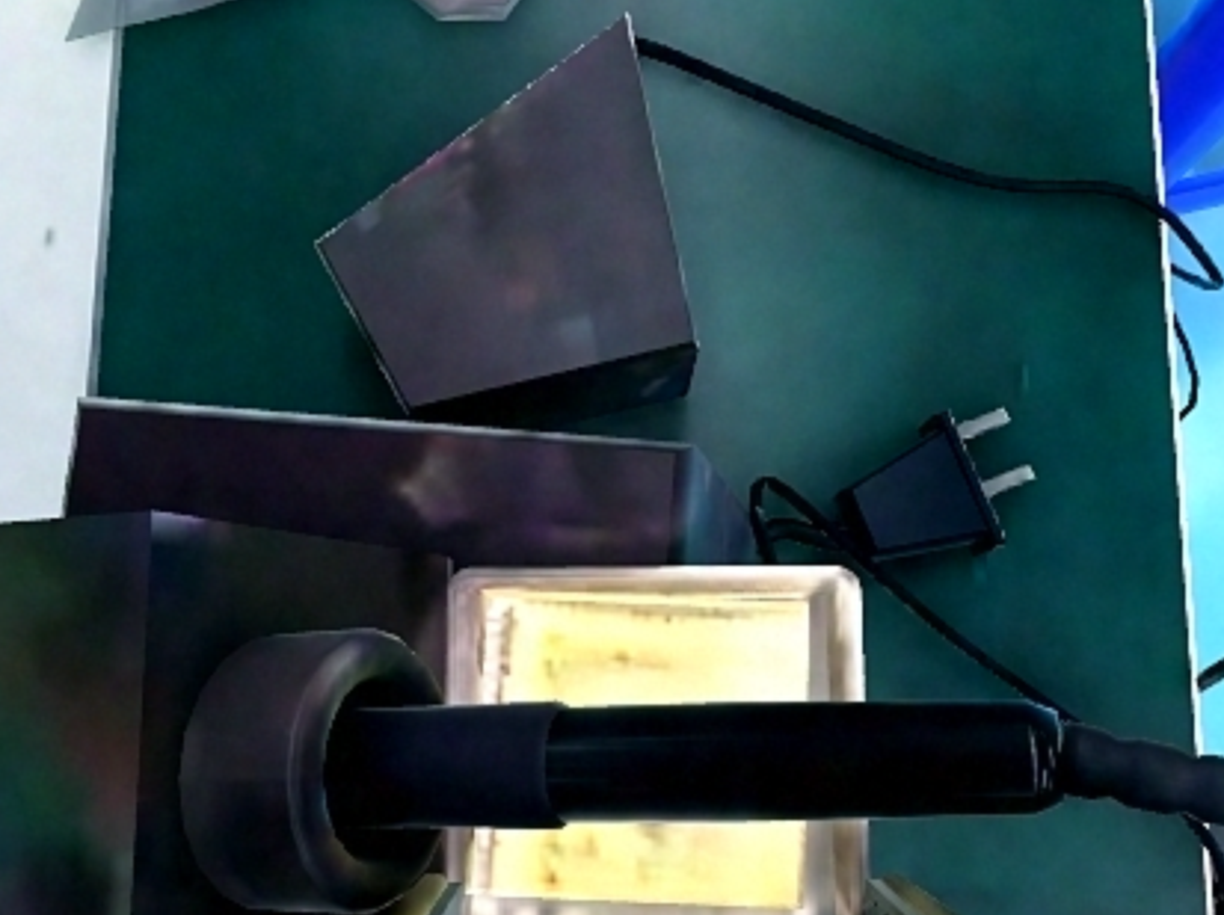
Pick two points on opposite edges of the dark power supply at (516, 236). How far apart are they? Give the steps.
Actual size: about 8.2 cm
Endpoints: (332, 278), (669, 203)
Size in pixels = sqrt((669 - 332)^2 + (278 - 203)^2) = 345 px
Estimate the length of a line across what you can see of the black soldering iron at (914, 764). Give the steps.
Actual size: about 1.3 cm
Endpoints: (913, 816), (916, 701)
Size in pixels = sqrt((916 - 913)^2 + (816 - 701)^2) = 115 px
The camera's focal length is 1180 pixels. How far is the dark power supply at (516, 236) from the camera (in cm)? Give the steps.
Depth = focal length * actual size / size in pixels = 1180 * 8.2 / 345 = 28.0 cm
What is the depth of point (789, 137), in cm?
33.8
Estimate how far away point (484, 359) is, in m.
0.28
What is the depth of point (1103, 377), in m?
0.33
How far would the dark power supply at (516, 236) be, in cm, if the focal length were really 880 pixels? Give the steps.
Depth = focal length * actual size / size in pixels = 880 * 8.2 / 345 = 20.9 cm
